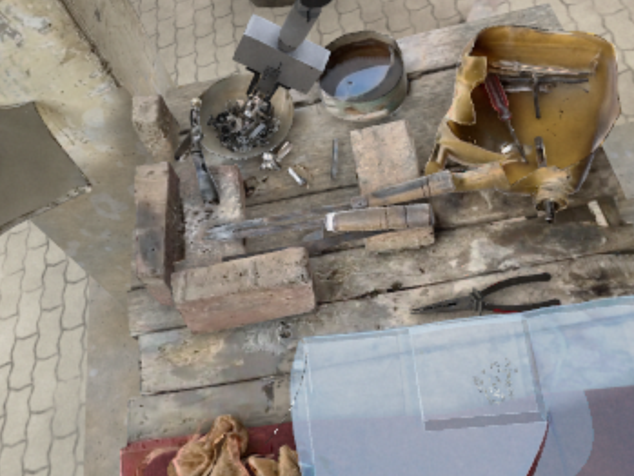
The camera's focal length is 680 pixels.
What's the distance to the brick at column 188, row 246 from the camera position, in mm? 1108
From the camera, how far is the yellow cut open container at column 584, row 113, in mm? 1146
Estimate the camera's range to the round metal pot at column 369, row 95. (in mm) 1207
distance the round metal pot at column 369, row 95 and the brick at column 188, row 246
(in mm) 415
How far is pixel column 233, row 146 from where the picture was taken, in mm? 1255
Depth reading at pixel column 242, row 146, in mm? 1241
